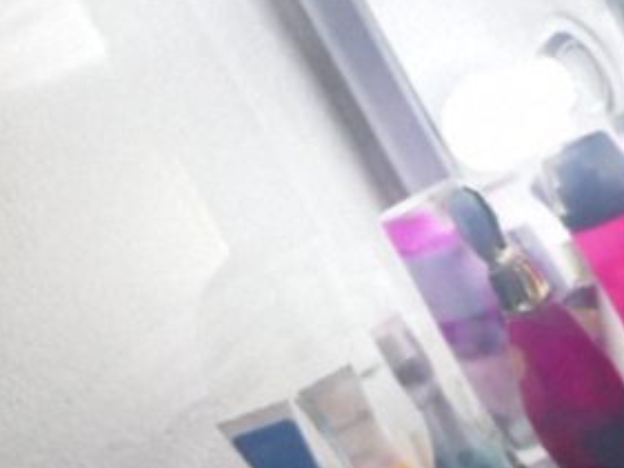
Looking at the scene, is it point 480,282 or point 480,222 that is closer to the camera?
point 480,222

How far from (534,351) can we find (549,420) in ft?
0.114

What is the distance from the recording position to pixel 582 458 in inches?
22.59

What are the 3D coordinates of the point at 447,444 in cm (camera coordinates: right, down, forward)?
(7.6, 11.9, 65.4)

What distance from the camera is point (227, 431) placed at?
642 mm

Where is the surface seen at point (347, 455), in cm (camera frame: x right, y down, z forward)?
(2.0, 12.6, 65.6)

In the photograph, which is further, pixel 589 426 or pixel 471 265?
pixel 471 265

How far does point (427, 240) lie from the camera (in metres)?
0.644

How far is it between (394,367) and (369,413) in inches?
1.17

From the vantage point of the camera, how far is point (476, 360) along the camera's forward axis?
0.652 meters

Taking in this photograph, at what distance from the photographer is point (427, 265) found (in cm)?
64.8

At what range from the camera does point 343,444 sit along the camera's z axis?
2.144ft

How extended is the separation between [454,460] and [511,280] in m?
0.134

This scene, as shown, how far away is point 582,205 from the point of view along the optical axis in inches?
22.45

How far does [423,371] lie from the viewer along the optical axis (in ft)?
2.136

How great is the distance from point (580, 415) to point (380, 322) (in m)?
0.129

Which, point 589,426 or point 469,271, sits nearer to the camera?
point 589,426

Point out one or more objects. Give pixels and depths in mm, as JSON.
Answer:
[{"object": "magenta perfume bottle", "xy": [558, 398], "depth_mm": 568}]
